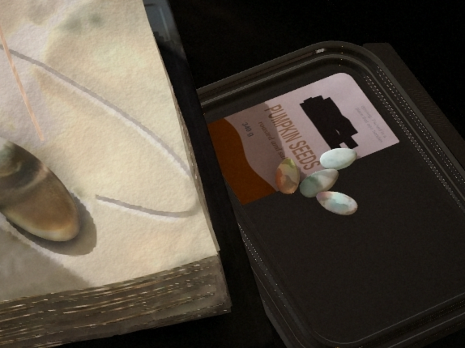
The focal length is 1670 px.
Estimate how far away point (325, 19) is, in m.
0.891
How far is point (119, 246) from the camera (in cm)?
70.0
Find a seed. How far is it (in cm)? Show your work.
Position in the image: (340, 205)
Edge pixels: (316, 195), (357, 209)
Size in the image = √((357 - 316)² + (209 - 195)²) = 43 px
Actual size ≈ 2.1 cm
Distance = focal length · actual size / size in the image = 1670 · 2.1 / 43 = 81.6 cm
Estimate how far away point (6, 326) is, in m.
0.700
